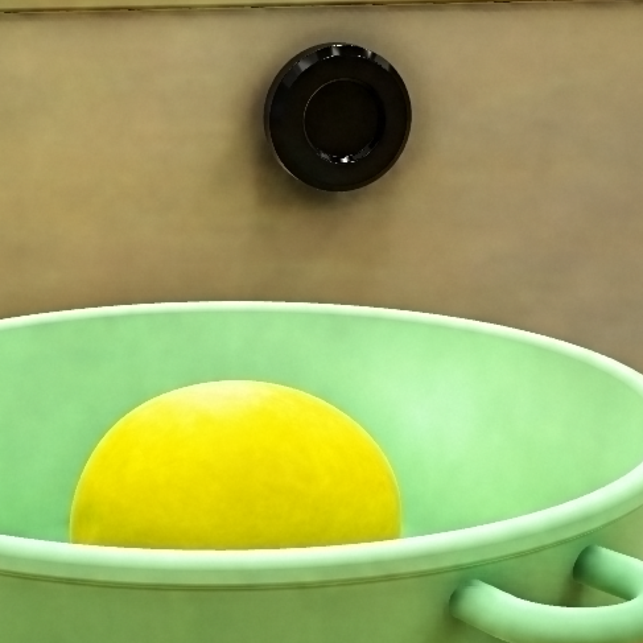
Q: I need the depth offset of pixel (202,153) relative to pixel (149,575), please. (in centimeters) Answer in JSON.
A: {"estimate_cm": 18.8}
Q: Taking depth into account, what's the distance between pixel (202,153) and pixel (82,197), in centimeters? Answer in JSON.
A: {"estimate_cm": 2.9}
Q: For this image, determine the depth of pixel (229,398). (in centimeters) Answer in JSON.
A: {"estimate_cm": 36.9}
Q: From the camera, how far is pixel (605,263), in centimeters? Answer in JSON.
A: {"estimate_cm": 51.5}
Q: Quick one: depth of pixel (559,301), in centimeters? Answer in JSON.
A: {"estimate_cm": 51.4}
Q: depth from camera for pixel (82,197)
(in centimeters) Answer in JSON.
A: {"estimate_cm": 47.7}
Q: Determine the distance from pixel (229,398) to pixel (559,301). (in centimeters) Answer in JSON.
A: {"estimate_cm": 16.4}
